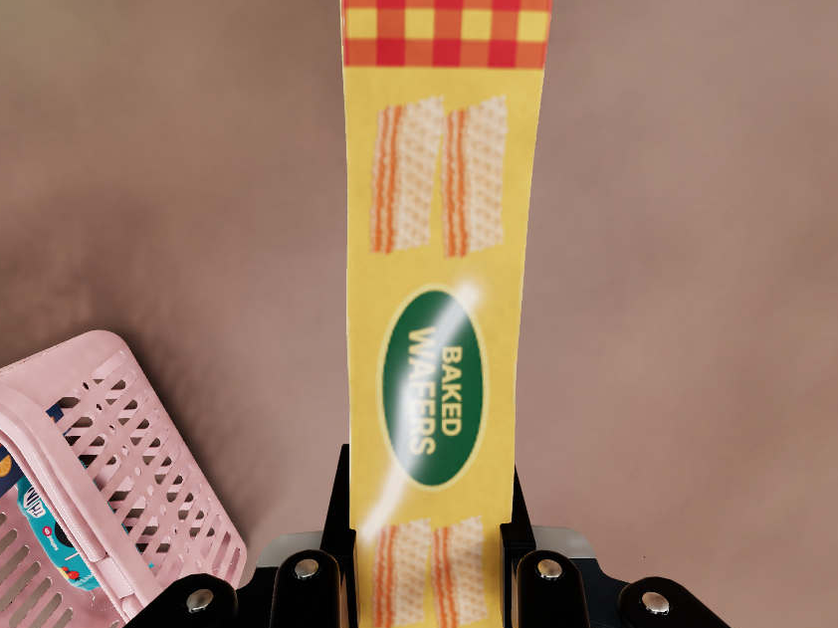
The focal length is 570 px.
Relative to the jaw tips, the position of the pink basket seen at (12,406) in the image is higher.
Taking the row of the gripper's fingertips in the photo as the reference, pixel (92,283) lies above it.
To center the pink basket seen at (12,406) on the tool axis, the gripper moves 215 millimetres left and 54 millimetres down.
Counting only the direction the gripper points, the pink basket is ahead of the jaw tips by 135 millimetres.
